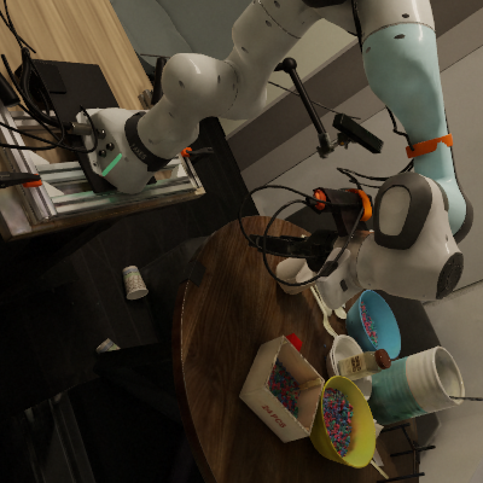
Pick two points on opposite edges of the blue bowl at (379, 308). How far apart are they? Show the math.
Physical size ≈ 17.3 cm
Edge pixels: (354, 303), (398, 355)
Size in pixels = √((398 - 354)² + (355 - 303)²) = 68 px
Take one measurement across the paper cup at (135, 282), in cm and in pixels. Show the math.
Physical size ≈ 13.6 cm
Edge pixels: (132, 265), (138, 298)
Size in pixels = √((138 - 132)² + (298 - 265)²) = 34 px
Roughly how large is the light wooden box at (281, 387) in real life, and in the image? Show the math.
Physical size ≈ 15.5 cm
Edge pixels: (254, 358), (313, 421)
Size in pixels = √((313 - 254)² + (421 - 358)²) = 86 px
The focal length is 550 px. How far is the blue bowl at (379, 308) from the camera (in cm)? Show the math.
Depth = focal length × physical size / size in pixels = 550 × 17.3 / 68 = 139.9 cm
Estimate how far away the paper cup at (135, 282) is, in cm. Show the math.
Depth = focal length × physical size / size in pixels = 550 × 13.6 / 34 = 220.0 cm
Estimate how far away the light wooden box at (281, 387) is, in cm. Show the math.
Depth = focal length × physical size / size in pixels = 550 × 15.5 / 86 = 99.1 cm
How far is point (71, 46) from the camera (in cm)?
140.9
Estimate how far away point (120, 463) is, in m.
1.216
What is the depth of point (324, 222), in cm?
249.0
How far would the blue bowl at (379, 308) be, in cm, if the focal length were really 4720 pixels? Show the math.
Depth = focal length × physical size / size in pixels = 4720 × 17.3 / 68 = 1200.8 cm
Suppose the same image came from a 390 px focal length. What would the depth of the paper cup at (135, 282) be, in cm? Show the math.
Depth = focal length × physical size / size in pixels = 390 × 13.6 / 34 = 156.0 cm
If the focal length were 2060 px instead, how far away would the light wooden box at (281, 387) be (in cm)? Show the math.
Depth = focal length × physical size / size in pixels = 2060 × 15.5 / 86 = 371.3 cm
